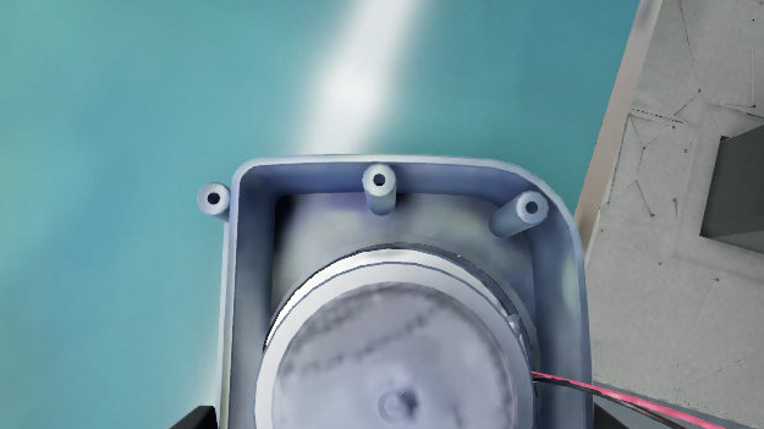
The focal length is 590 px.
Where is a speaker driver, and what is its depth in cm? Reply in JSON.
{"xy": [382, 401], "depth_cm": 9.1}
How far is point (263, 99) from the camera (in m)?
0.152
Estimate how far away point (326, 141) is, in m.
0.151
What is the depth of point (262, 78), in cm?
15.3
